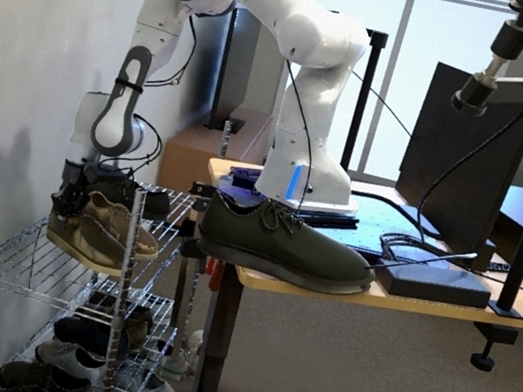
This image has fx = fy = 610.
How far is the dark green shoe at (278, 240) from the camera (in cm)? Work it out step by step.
True size ≈ 30.5 cm
Endpoints: (204, 215), (375, 273)
Size in the image = √((375 - 204)² + (273 - 215)²) = 181 px
Depth = focal length · true size / size in the image = 610 · 30.5 / 181 = 102.8 cm
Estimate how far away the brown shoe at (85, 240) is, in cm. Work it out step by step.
True size ≈ 10.8 cm
Endpoints: (75, 259), (97, 221)
Size in the image = √((97 - 75)² + (259 - 221)²) = 44 px
Depth = focal length · true size / size in the image = 610 · 10.8 / 44 = 149.7 cm
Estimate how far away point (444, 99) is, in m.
1.501
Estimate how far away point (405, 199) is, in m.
1.604
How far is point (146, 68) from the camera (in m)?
1.373
